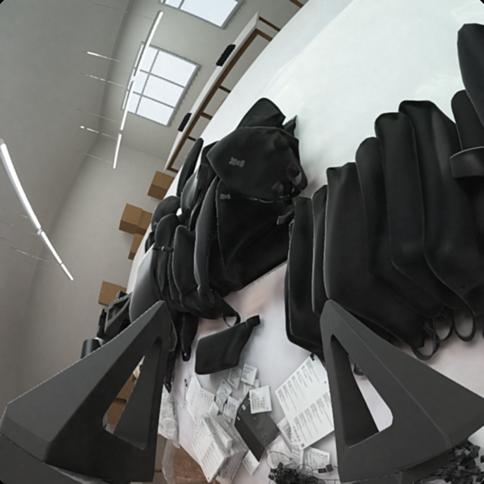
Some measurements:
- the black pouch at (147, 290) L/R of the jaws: left
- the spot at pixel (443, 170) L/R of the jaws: right
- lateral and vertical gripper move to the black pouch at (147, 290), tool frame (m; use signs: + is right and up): -0.129, -0.130
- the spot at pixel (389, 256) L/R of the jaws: right
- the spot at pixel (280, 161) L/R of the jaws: right
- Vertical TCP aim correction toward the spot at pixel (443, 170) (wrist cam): up
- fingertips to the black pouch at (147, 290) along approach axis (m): 0.147
